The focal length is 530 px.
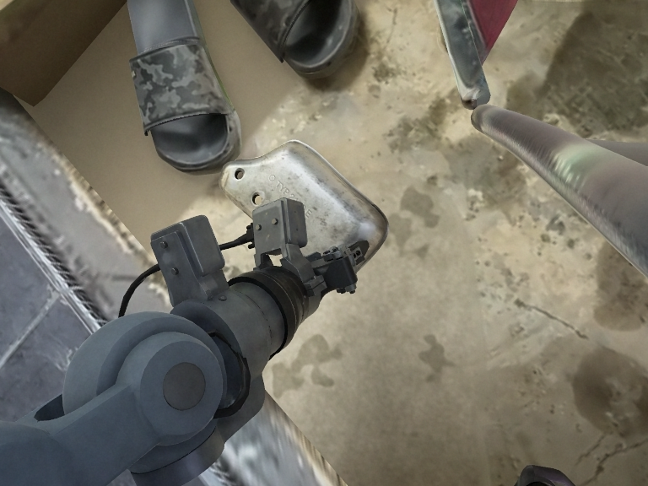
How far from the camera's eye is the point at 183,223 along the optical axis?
36.6 centimetres

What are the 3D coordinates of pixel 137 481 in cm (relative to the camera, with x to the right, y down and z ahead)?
(-11.2, 14.3, 32.1)

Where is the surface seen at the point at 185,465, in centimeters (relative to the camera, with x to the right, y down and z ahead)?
(-8.2, 13.2, 31.6)

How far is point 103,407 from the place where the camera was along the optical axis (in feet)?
0.905

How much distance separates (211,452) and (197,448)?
1.1 cm

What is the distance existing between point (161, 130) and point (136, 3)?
0.176 meters

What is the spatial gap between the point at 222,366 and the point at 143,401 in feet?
0.216

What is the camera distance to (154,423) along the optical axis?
289mm

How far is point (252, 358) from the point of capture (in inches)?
14.36

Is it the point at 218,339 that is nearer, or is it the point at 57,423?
the point at 57,423

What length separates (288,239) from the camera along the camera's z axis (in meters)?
0.447

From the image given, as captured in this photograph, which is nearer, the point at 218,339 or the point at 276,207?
the point at 218,339

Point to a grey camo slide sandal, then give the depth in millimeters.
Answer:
[194, 139], 649 millimeters

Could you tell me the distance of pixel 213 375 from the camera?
318 mm

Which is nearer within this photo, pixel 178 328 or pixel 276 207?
pixel 178 328

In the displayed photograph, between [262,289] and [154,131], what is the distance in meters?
0.356

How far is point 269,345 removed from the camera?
383mm

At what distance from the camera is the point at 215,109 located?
61.9 centimetres
